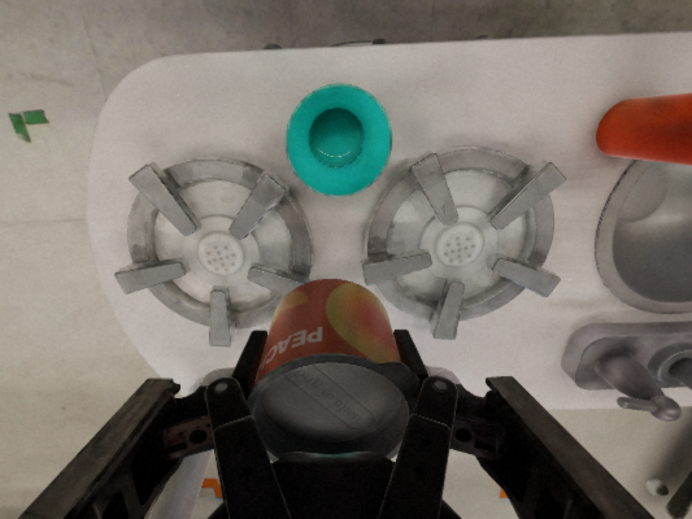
Nearer to camera: the faucet handle at (644, 387), or the peach can at (322, 317)?
The peach can.
Nearer to camera: the orange-red squeeze bottle at (686, 121), or point (195, 354)?
The orange-red squeeze bottle at (686, 121).
Nearer to camera: point (360, 69), or point (307, 509)?
Point (307, 509).
Nearer to camera: the teal cup at (349, 153), or point (444, 379)?
Point (444, 379).
Nearer to camera: point (169, 410), or point (649, 92)?
Point (169, 410).
Range to point (253, 204)?
19.4 centimeters.
The peach can at (322, 317) and the teal cup at (349, 153): distance?
12.2 centimeters.
